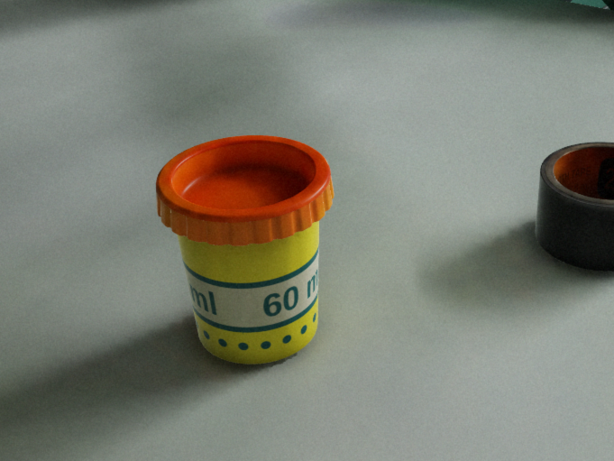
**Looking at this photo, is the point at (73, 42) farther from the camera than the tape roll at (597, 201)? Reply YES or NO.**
YES

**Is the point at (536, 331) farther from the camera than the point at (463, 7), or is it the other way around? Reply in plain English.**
the point at (463, 7)

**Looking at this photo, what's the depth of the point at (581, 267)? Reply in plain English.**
Around 33.4 centimetres.

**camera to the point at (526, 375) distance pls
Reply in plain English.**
Depth: 29.1 centimetres.

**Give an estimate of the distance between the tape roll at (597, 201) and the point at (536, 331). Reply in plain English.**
The distance is about 4.9 centimetres.

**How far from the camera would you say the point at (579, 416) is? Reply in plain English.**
I'd say 27.5 centimetres.

